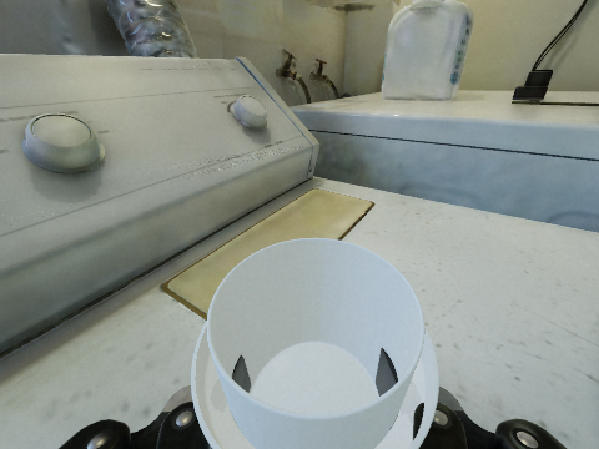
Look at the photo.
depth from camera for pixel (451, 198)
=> About 390 millimeters.
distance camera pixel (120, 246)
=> About 198 millimeters.
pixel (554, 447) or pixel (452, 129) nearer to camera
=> Pixel (554, 447).
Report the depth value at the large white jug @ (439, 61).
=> About 536 millimeters.
